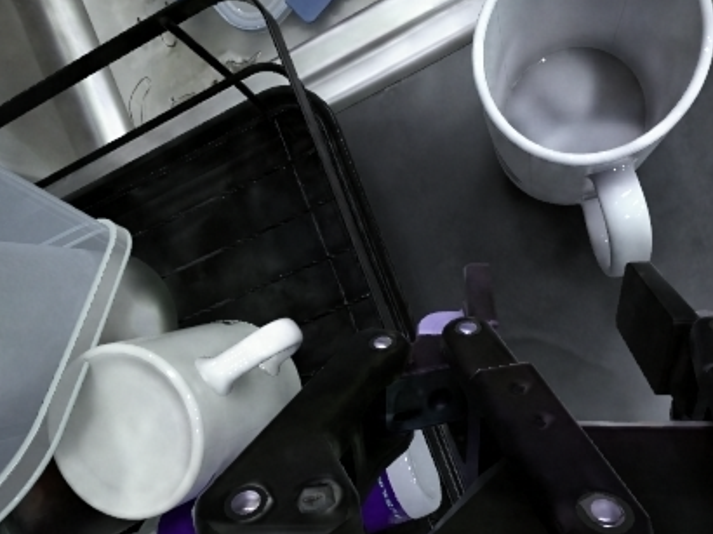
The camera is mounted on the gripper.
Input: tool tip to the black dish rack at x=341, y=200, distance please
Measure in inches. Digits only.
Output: 3.5
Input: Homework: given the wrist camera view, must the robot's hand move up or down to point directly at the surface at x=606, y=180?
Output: up
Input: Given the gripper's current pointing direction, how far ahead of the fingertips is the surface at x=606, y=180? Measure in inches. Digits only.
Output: 2.9
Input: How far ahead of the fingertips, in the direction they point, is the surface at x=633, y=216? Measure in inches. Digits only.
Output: 2.5
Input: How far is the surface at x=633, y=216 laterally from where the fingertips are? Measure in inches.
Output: 1.7 to the right
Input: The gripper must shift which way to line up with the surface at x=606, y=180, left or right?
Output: right
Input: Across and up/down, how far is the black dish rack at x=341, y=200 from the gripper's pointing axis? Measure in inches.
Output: 2.8 to the left, then 0.4 up
